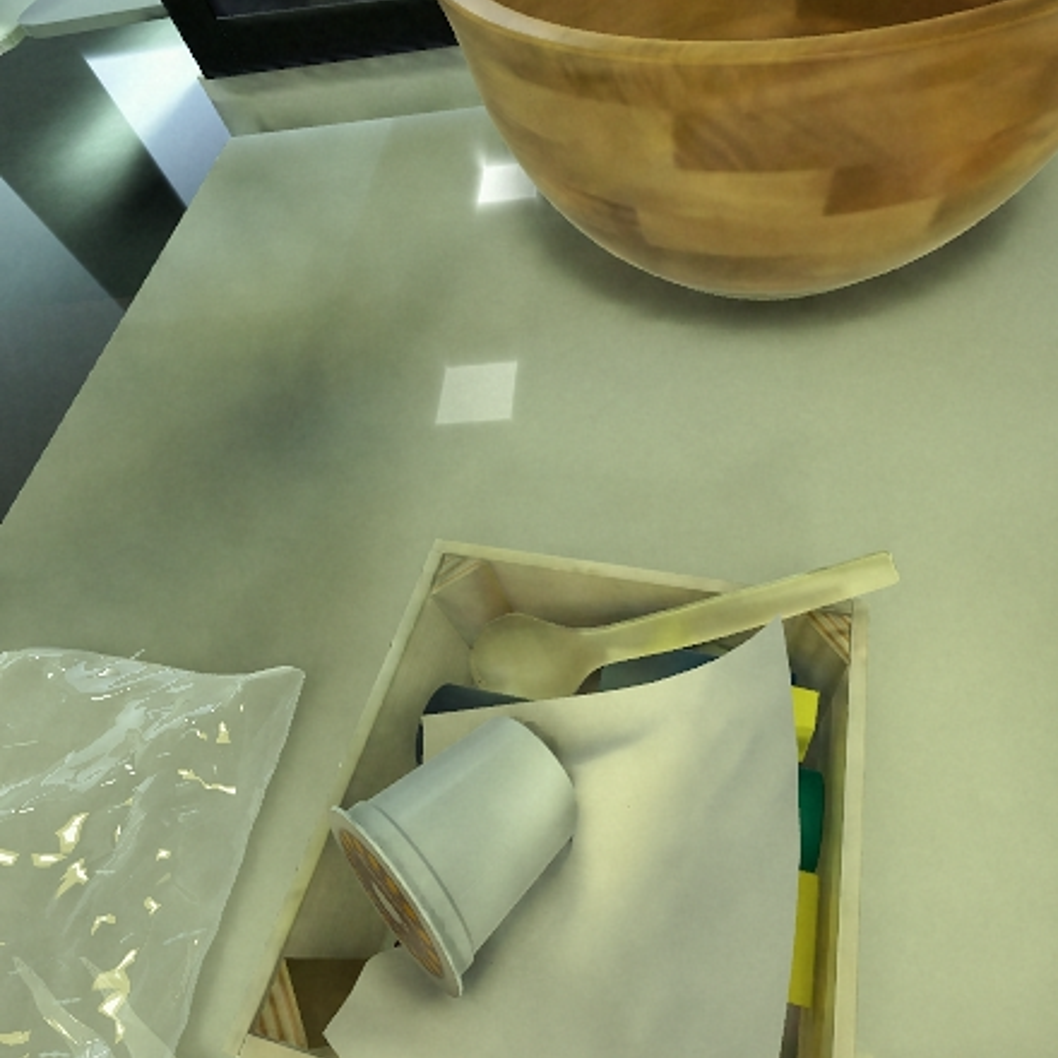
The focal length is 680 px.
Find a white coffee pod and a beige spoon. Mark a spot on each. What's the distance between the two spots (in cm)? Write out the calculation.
White coffee pod: at (465, 833), depth ≈ 15.2 cm
Beige spoon: at (551, 657), depth ≈ 23.9 cm
Offset across the image ≈ 2.2 cm
Depth offset = 23.9 - 15.2 = 8.7 cm
Distance = √(offset across the image² + depth offset²) = √(2.2² + 8.7²) = 9.0 cm
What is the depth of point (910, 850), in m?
0.209
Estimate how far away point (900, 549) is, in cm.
26.5
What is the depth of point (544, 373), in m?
0.341
